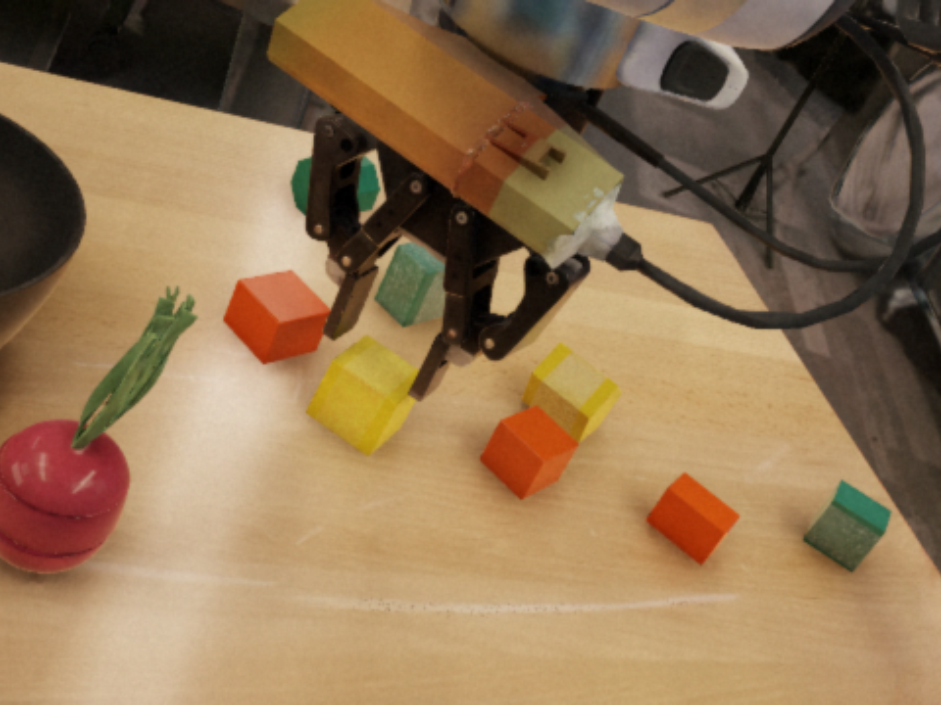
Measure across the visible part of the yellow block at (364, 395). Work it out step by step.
Real span ~ 5.0 cm
Endpoints: (338, 436), (393, 352)
Apparent span = sqrt((393 - 338)**2 + (436 - 352)**2) = 100 px
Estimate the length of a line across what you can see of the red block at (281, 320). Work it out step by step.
Real span ~ 5.3 cm
Endpoints: (241, 278), (311, 352)
Apparent span = sqrt((311 - 241)**2 + (352 - 278)**2) = 102 px
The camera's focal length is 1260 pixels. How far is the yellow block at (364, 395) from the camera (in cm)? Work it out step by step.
Depth = focal length * real span / apparent span = 1260 * 5.0 / 100 = 63.0 cm
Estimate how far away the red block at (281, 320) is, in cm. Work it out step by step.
Depth = focal length * real span / apparent span = 1260 * 5.3 / 102 = 65.5 cm
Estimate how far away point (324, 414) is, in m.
0.613
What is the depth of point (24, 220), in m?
0.591
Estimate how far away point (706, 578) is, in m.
0.646
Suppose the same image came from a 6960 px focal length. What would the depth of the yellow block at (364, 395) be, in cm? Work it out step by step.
Depth = focal length * real span / apparent span = 6960 * 5.0 / 100 = 348.0 cm
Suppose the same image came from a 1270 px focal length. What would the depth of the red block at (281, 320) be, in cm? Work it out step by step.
Depth = focal length * real span / apparent span = 1270 * 5.3 / 102 = 66.0 cm
